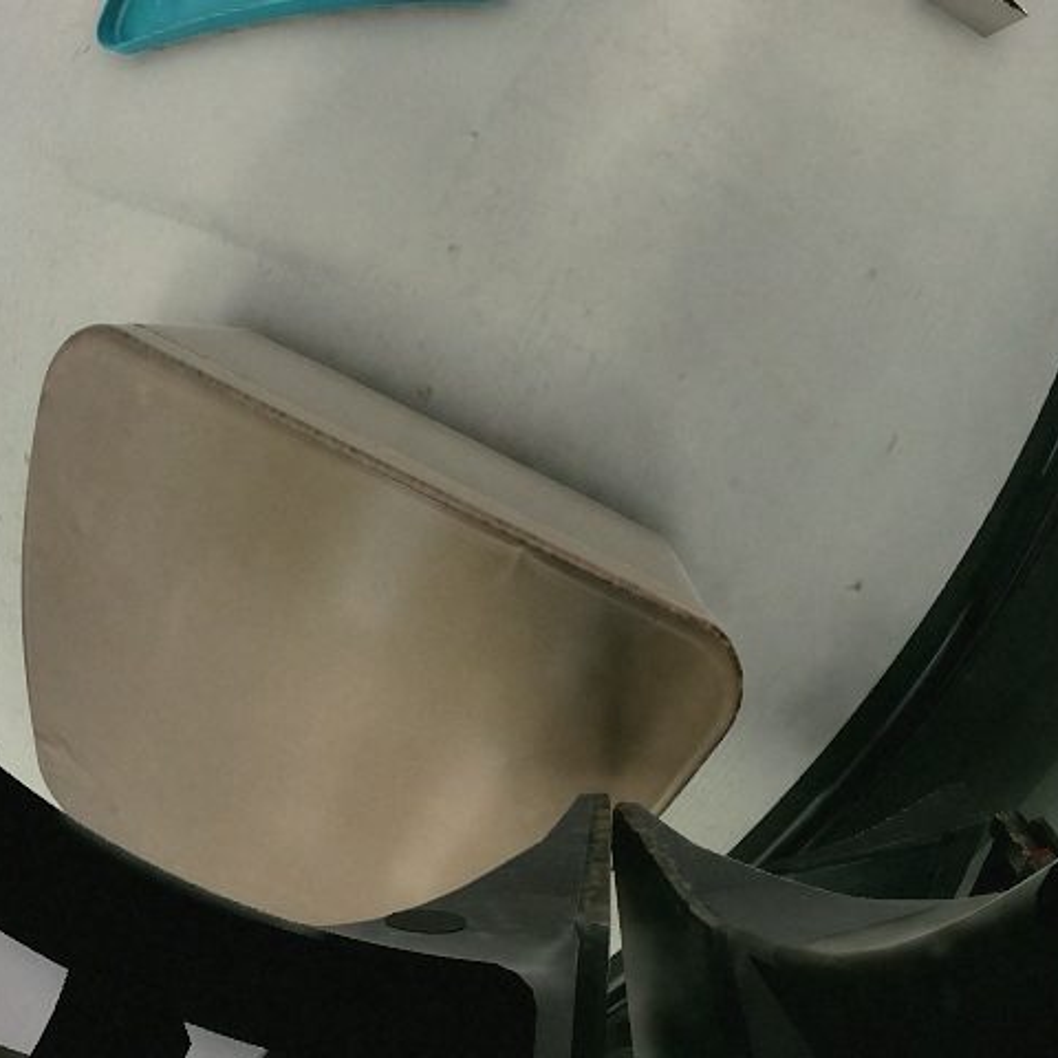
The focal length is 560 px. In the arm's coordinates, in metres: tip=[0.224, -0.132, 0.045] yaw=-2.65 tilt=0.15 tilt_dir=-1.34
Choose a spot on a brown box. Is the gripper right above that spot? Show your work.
Brown box: pixel (499, 483)
Going straight down, the gripper lands at: (606, 744)
Offset right in the image: about -0.023 m
Offset up in the image: about 0.052 m
Image right, in the arm's axes = (cos(yaw), sin(yaw)) = (cos(-2.65), sin(-2.65)) = (-0.882, -0.472)
Image up, in the arm's axes = (-sin(yaw), cos(yaw)) = (0.472, -0.882)
Move = offset right * image right + offset up * image up = -0.023 * (-0.882, -0.472) + 0.052 * (0.472, -0.882) = (0.045, -0.035) m
Goal = tip + move = (0.224, -0.132) + (0.045, -0.035) = (0.269, -0.167) m
Distance to move = sqrt(0.045^2 + (-0.035)^2) = 0.057 m
Lined up (within 0.02 m)? 0.057 >= 0.02, so no
